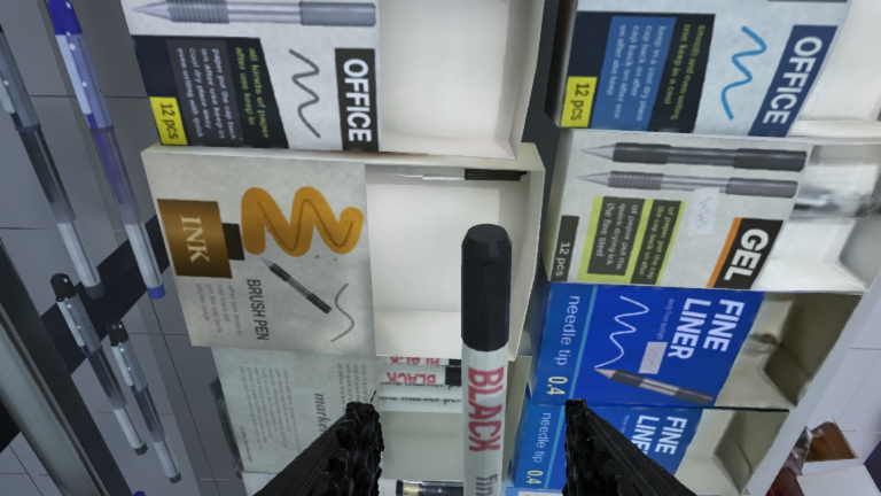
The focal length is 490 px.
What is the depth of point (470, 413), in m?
0.113
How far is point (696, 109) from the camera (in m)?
0.186
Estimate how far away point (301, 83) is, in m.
0.181
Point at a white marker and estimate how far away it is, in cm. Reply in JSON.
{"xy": [477, 469], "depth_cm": 12.2}
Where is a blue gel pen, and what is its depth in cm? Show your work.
Location: (134, 225)
Edge pixels: (103, 133), (158, 299)
Size in the image = √((158 - 103)² + (299 - 133)²) = 175 px
Real size ≈ 8.7 cm
Distance from the camera = focal length · real size / size in the image = 490 · 8.7 / 175 = 24.4 cm
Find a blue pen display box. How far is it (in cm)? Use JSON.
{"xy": [690, 358], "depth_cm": 24.4}
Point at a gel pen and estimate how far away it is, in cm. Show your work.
Location: (79, 246)
Edge pixels: (29, 130), (96, 298)
Size in the image = √((96 - 29)² + (298 - 130)²) = 181 px
Real size ≈ 8.7 cm
Distance from the camera = focal length · real size / size in the image = 490 · 8.7 / 181 = 23.6 cm
